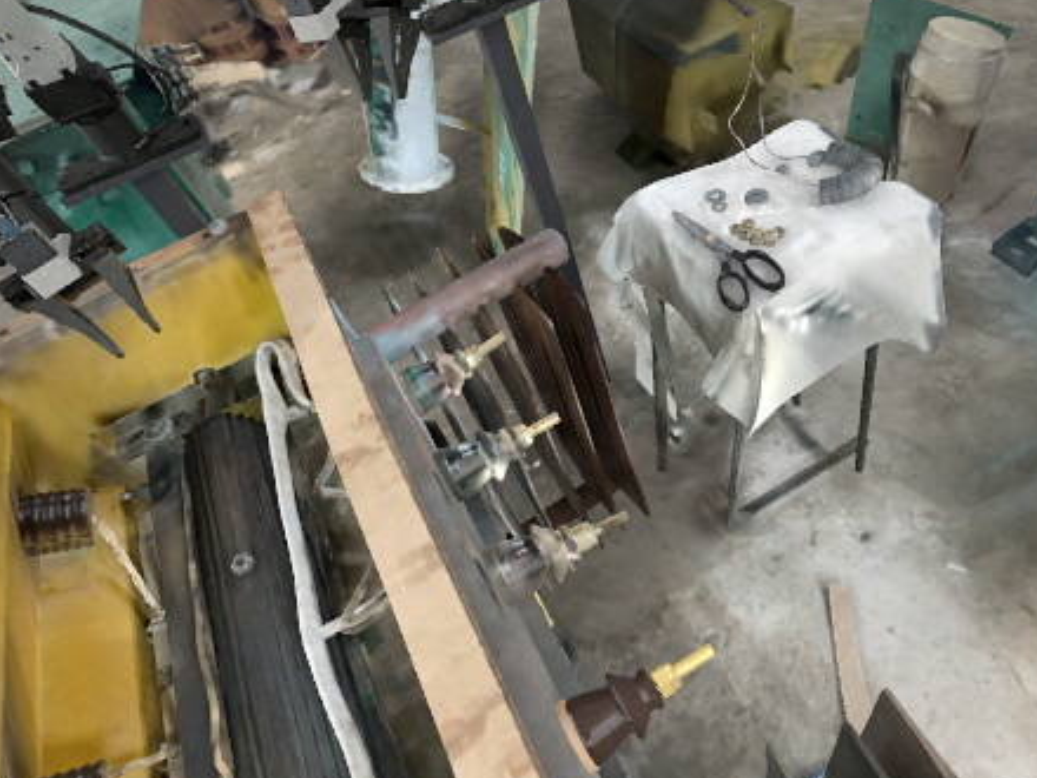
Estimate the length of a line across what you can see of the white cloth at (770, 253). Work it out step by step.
Real size: about 36.7 cm
Opposite edges: (728, 158), (823, 374)
Apparent size = sqrt((823 - 728)^2 + (374 - 158)^2) = 236 px
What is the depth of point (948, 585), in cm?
137.8
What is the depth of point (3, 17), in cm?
77.4
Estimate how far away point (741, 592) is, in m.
1.436
